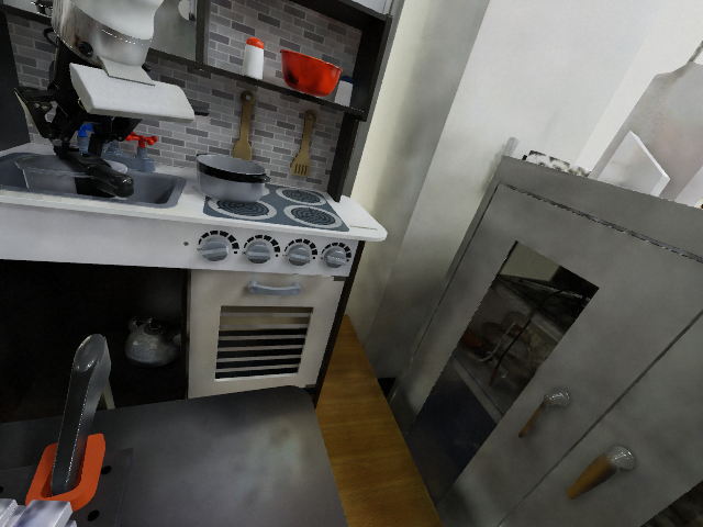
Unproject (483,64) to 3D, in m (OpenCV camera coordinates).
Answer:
(0.314, -0.473, 0.717)

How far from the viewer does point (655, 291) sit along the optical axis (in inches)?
17.92

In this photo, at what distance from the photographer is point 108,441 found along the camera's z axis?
220 mm

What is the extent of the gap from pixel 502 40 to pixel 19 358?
122.0 centimetres

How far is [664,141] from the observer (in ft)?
1.780

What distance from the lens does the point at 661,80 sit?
553mm

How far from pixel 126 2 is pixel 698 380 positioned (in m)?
0.835

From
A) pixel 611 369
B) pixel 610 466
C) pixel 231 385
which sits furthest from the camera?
pixel 231 385

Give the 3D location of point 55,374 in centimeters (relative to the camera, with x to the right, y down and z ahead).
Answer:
(-64.5, 24.3, 65.8)

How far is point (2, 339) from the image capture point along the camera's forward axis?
53.0 cm

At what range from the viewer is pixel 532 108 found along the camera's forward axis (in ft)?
2.687

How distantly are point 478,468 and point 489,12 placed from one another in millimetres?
1034

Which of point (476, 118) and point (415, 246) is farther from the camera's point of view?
point (415, 246)

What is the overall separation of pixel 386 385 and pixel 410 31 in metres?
1.263

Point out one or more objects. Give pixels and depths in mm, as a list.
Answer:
- wooden utensil (241,145): 677 mm
- grey pot (211,168): 516 mm
- cabinet door (525,385): 627 mm
- silver kettle (153,348): 698 mm
- red bowl (301,76): 522 mm
- white container (257,46): 505 mm

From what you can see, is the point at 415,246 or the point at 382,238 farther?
the point at 415,246

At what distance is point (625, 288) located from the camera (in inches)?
19.22

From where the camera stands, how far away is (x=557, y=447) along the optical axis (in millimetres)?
558
